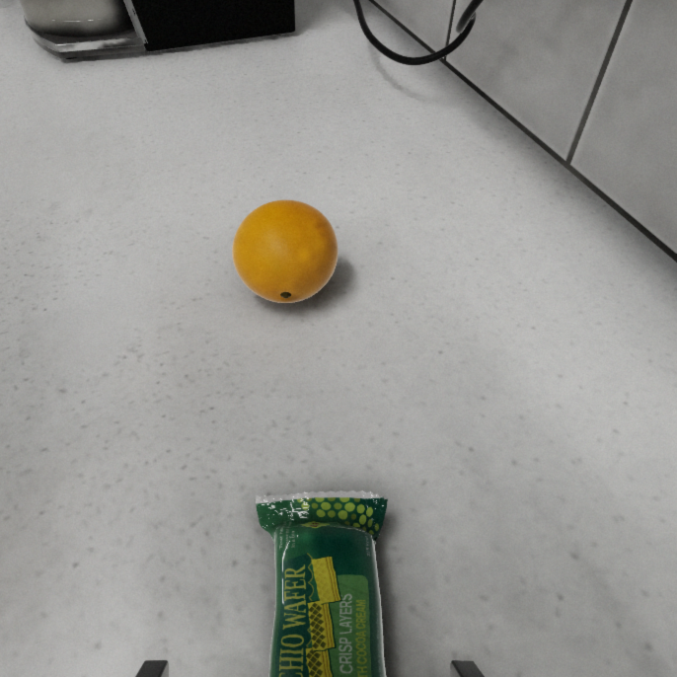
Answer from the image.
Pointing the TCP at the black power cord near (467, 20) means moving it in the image up.
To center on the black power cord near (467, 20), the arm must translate right.
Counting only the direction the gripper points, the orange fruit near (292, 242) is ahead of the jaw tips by 10 cm.
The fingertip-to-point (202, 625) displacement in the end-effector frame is 4 cm to the left, 0 cm up and 4 cm forward.
